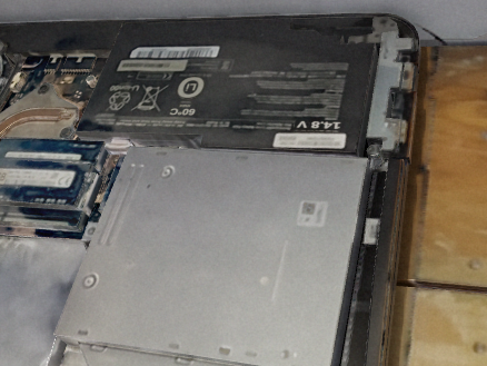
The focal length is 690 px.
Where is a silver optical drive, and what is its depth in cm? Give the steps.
Location: (230, 230)
Endpoints: (79, 269), (392, 287)
Size in pixels = sqrt((392 - 79)**2 + (287 - 269)**2) = 314 px
Actual size ~ 14.4 cm
Depth = focal length * actual size / size in pixels = 690 * 14.4 / 314 = 31.6 cm
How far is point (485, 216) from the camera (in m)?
0.315
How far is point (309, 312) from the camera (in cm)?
28.5
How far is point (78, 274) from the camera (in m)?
0.321
